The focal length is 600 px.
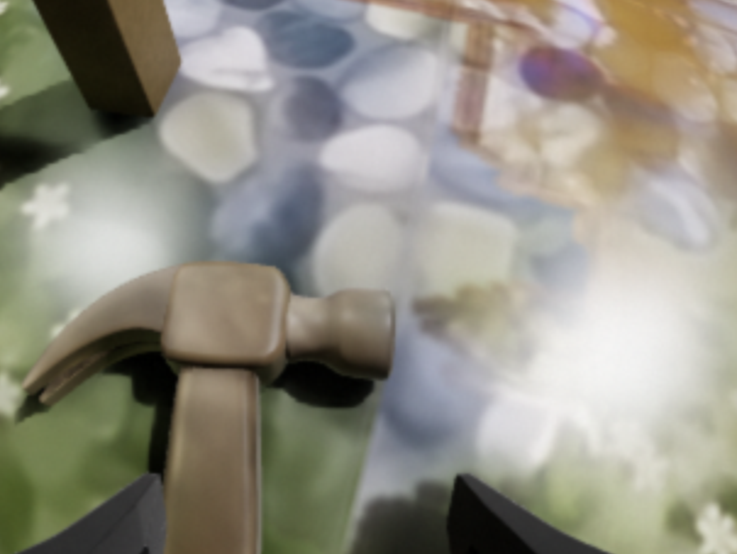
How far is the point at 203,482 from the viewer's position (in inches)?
6.32

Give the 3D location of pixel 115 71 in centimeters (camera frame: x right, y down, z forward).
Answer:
(-10.1, -8.2, 21.6)

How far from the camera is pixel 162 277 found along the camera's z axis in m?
0.18

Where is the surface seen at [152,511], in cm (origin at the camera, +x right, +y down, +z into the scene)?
(-3.8, 4.3, 9.7)

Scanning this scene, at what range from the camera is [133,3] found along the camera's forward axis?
7.72 inches

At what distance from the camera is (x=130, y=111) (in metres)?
0.24

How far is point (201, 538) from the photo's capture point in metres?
0.15

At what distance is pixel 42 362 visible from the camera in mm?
170

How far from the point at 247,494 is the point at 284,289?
64 millimetres

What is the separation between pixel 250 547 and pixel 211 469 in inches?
1.00

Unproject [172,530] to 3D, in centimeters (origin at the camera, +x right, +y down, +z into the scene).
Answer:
(-5.4, 7.3, 15.4)

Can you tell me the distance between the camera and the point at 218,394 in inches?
6.79

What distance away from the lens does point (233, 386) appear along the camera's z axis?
0.17 m

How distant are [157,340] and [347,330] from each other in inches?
2.45

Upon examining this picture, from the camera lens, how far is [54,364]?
0.560 feet

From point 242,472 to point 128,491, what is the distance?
7.3 cm

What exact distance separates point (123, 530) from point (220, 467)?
0.08 meters
